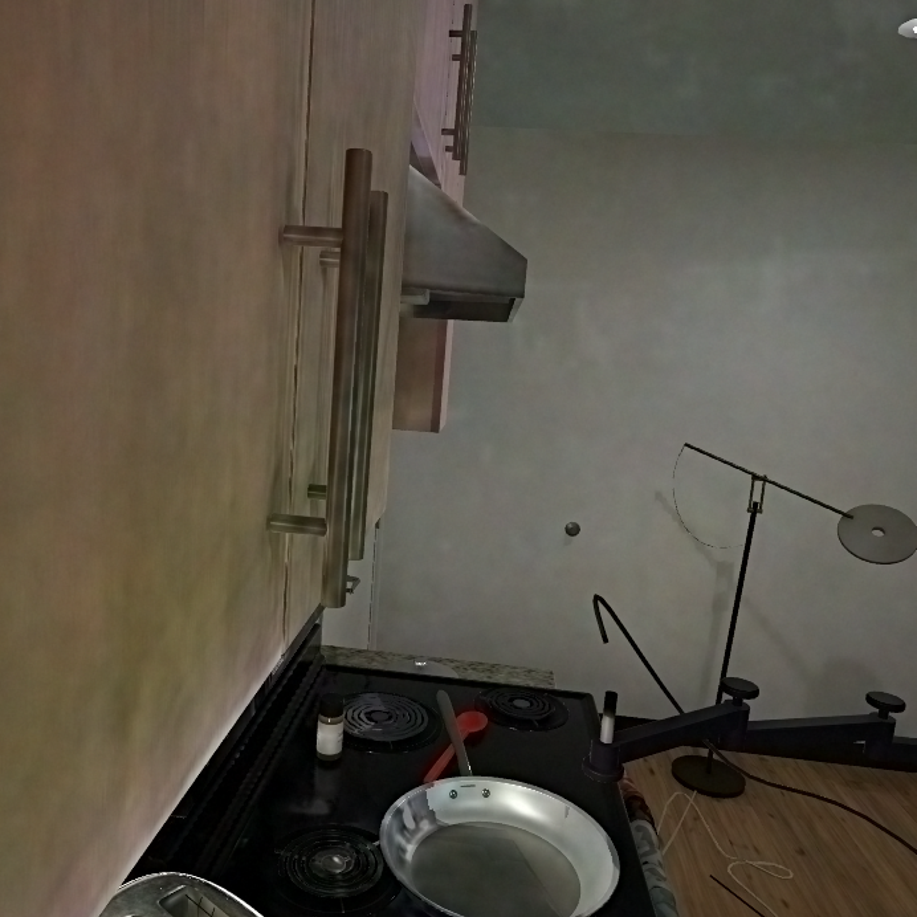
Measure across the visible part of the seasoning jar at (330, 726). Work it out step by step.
Physical size ≈ 11.1 cm
Edges: (328, 760), (332, 693)
Apparent size = √((332 - 328)² + (760 - 693)²) = 67 px
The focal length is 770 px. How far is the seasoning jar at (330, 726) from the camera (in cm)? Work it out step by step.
Depth = focal length · physical size / apparent size = 770 · 11.1 / 67 = 127.6 cm
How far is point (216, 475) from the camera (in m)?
0.292
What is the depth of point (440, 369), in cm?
159.0
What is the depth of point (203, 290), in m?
0.264
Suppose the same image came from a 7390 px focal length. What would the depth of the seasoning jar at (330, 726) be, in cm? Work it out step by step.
Depth = focal length · physical size / apparent size = 7390 · 11.1 / 67 = 1224.3 cm
